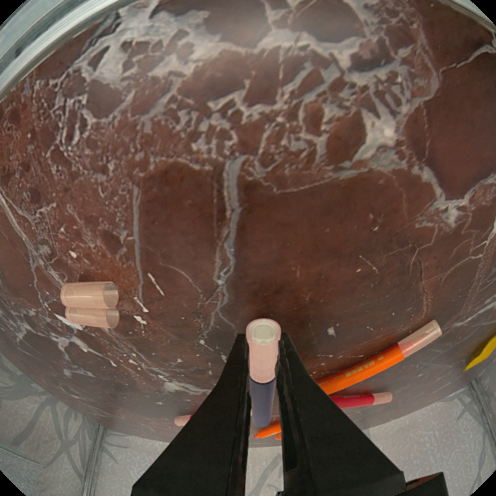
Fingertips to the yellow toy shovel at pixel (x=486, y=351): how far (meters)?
0.432 meters
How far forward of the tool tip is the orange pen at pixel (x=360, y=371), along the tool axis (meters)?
0.014 meters
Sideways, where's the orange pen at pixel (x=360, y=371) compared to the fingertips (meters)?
0.082 meters right
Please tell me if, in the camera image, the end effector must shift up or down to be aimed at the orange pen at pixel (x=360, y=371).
down
